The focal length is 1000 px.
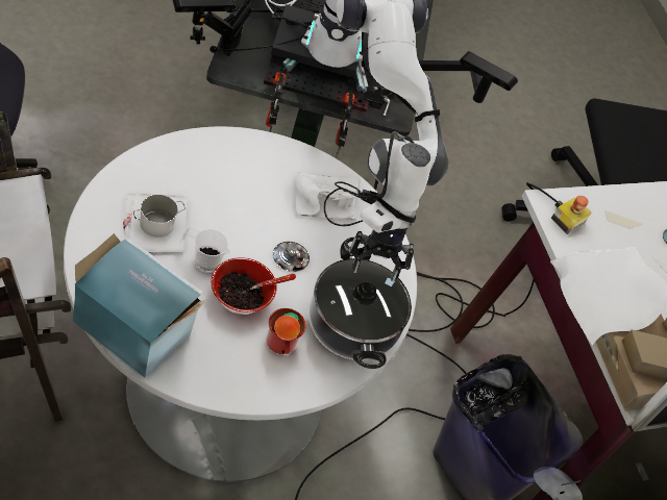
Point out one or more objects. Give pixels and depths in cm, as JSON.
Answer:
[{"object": "white rectangular sheet", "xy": [620, 289], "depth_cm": 265.7}, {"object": "red cup", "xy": [274, 343], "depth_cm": 238.6}, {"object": "bin", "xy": [500, 401], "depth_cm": 296.4}, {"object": "clear measuring cup", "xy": [202, 239], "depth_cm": 250.9}, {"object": "blue box", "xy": [116, 305], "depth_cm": 220.9}, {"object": "stop button", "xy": [566, 215], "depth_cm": 284.8}]

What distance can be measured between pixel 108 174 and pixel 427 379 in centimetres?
133.1

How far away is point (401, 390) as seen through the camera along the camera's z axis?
3321mm

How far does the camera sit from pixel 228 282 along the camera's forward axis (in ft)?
8.158

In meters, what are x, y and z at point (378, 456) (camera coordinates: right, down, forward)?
(0.143, 0.652, 3.154)

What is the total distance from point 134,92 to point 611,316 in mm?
2105

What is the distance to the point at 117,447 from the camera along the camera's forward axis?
117.25 inches

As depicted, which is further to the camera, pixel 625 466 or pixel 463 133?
pixel 463 133

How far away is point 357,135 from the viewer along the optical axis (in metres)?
3.994

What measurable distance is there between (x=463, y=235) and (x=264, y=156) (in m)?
1.231

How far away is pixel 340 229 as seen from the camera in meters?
2.698

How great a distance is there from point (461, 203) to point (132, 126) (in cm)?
129.0

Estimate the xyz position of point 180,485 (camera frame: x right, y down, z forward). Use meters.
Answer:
(-0.450, 0.696, 2.950)

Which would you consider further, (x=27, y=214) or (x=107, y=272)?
(x=27, y=214)

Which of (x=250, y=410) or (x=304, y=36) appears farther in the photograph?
(x=304, y=36)

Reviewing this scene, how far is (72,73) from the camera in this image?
3.852 metres

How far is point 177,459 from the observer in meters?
2.986

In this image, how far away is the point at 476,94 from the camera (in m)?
2.752
